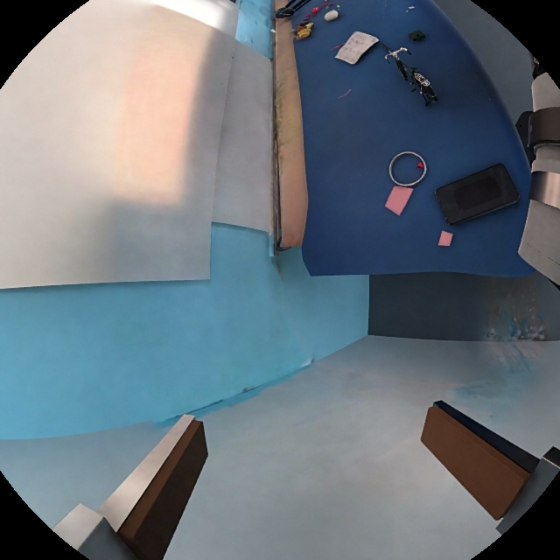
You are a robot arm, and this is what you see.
Of the two candidates, the surface at x=234, y=511 and the surface at x=122, y=469, the one nearest the TCP is the surface at x=234, y=511.
The forward distance from the fingertips along the approach axis to the surface at x=227, y=510 is 6.2 inches.
To face the surface at x=227, y=510 head-on, the arm should shift in its camera frame down.
In the photo, the surface at x=227, y=510 is found to the left of the gripper.
